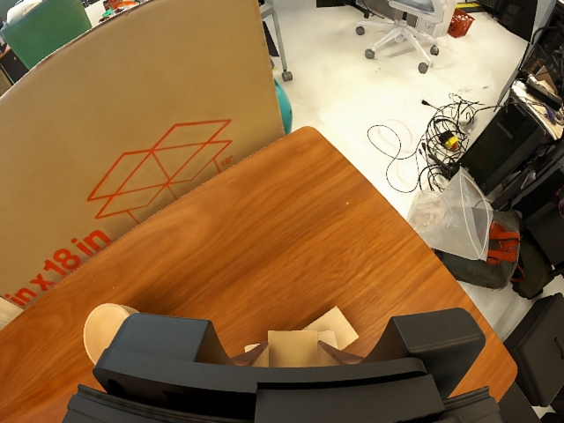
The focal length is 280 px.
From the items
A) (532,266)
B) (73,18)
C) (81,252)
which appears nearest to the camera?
(81,252)

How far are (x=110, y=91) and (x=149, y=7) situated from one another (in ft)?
0.22

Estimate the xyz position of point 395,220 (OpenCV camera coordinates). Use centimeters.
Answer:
(10.1, 0.8, 23.2)

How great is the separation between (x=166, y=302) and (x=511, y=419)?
3.933 ft

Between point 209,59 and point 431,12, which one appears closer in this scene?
point 209,59

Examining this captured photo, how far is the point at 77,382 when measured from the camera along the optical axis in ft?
0.55

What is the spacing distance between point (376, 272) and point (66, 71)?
28.0cm

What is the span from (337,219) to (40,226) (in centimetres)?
27.2

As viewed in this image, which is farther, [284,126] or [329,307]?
[284,126]

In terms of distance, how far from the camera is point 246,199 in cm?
24.5

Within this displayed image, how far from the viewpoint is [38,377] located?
165 mm

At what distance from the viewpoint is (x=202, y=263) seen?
0.721ft

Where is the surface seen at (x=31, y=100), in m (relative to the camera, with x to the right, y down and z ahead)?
(-0.175, -0.078, 0.125)

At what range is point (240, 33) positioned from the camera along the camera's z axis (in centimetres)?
19.0

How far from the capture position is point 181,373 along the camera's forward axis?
0.04 m

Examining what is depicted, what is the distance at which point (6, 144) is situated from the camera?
128mm

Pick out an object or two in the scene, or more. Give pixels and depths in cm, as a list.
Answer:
- swivel chair (416, 9): 111.2 cm
- yellow blocky gadget (451, 138): 116.3 cm

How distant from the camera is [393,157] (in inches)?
45.64
